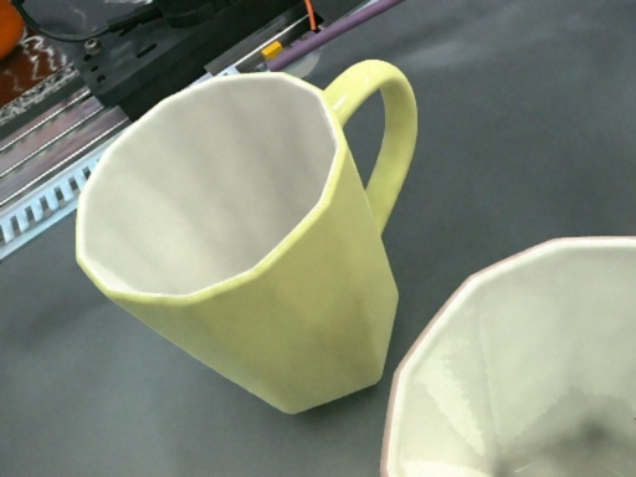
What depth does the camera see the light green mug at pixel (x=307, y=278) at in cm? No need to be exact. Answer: approx. 15cm
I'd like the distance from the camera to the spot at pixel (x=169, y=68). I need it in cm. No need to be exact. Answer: approx. 39cm
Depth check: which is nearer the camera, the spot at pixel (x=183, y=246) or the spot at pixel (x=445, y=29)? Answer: the spot at pixel (x=183, y=246)
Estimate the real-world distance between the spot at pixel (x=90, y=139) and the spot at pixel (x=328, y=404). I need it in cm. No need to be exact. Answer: approx. 27cm
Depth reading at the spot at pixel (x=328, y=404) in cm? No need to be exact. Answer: approx. 23cm
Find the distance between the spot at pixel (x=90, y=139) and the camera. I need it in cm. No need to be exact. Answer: approx. 40cm
